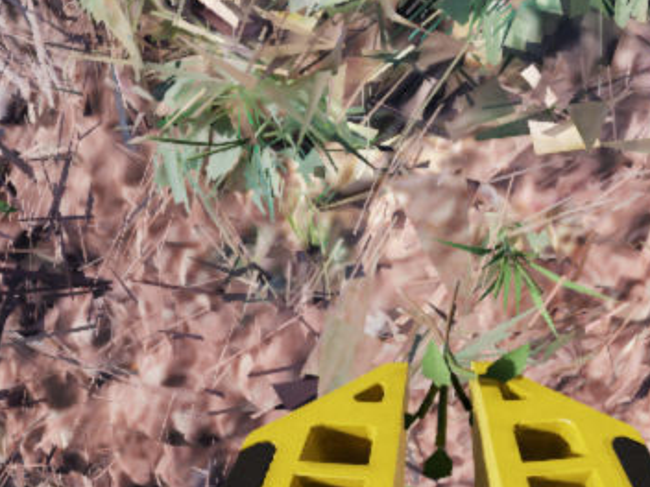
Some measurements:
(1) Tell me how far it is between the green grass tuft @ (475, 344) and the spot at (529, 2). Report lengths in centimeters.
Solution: 10.4 cm.
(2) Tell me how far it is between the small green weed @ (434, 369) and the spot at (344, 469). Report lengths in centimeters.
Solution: 2.3 cm.
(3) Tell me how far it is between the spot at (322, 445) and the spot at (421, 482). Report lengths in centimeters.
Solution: 18.6 cm.
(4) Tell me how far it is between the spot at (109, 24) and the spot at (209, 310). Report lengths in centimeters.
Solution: 13.4 cm.
